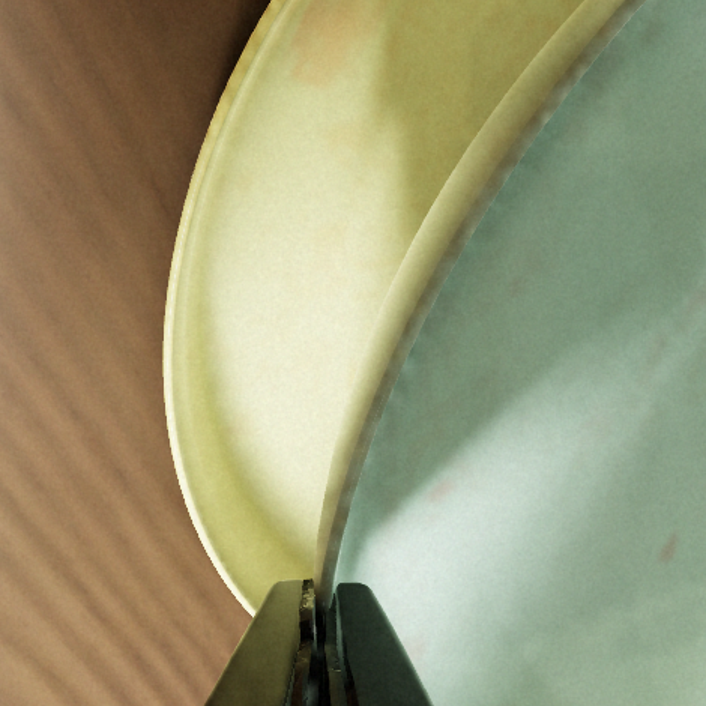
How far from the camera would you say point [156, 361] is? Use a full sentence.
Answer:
The distance between the camera and point [156, 361] comes out to 15cm.
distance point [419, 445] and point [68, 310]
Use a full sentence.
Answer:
Point [419, 445] and point [68, 310] sit about 6cm from each other.
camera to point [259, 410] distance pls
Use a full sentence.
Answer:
The depth at point [259, 410] is 16cm.
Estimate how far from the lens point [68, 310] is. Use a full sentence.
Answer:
In camera coordinates, point [68, 310] has a depth of 14cm.
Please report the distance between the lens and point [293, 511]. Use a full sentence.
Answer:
The range from the camera to point [293, 511] is 17cm.
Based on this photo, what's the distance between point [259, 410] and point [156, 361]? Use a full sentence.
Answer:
Taking depth into account, point [259, 410] and point [156, 361] are 2cm apart.
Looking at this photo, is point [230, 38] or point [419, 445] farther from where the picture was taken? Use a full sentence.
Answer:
From the camera's viewpoint, the farther of point [230, 38] and point [419, 445] is point [230, 38].
